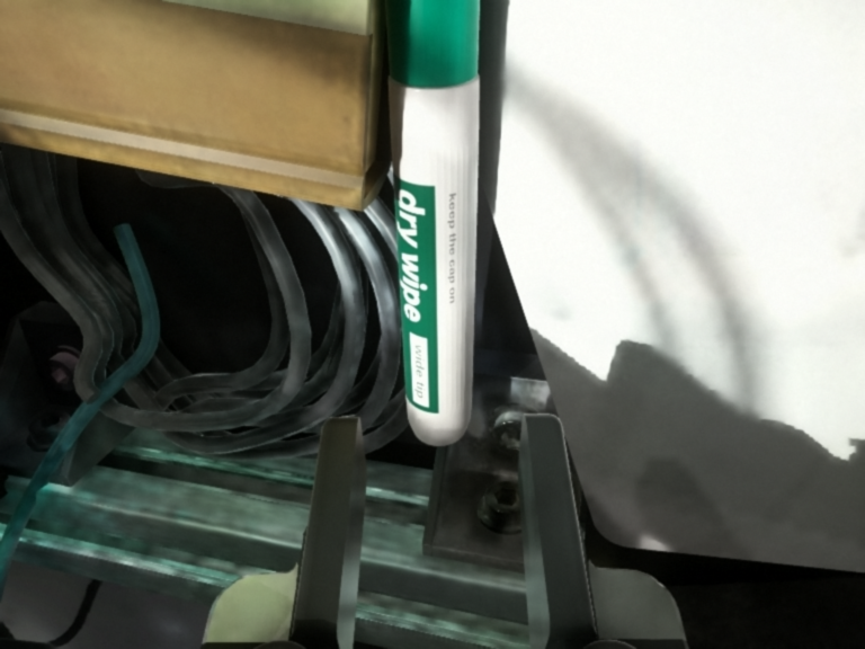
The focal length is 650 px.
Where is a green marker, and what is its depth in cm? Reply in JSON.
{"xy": [436, 390], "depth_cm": 15.8}
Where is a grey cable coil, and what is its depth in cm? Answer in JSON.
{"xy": [247, 400], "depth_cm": 20.5}
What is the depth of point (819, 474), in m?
0.138
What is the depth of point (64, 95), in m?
0.119
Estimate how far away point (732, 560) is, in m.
0.209
